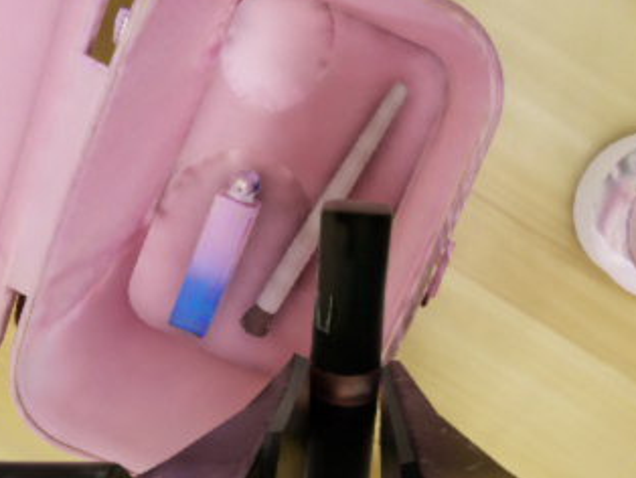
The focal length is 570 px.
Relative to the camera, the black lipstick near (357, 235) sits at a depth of 12.8 centimetres.
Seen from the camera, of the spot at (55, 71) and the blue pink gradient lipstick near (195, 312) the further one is the blue pink gradient lipstick near (195, 312).
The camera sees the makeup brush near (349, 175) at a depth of 26.5 centimetres.
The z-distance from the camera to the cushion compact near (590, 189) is 25.0 centimetres.
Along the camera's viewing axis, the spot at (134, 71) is 19.2 centimetres out.
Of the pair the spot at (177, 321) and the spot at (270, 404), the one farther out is the spot at (177, 321).
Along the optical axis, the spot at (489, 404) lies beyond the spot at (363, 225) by 17.5 centimetres.
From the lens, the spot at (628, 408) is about 29.4 centimetres away.
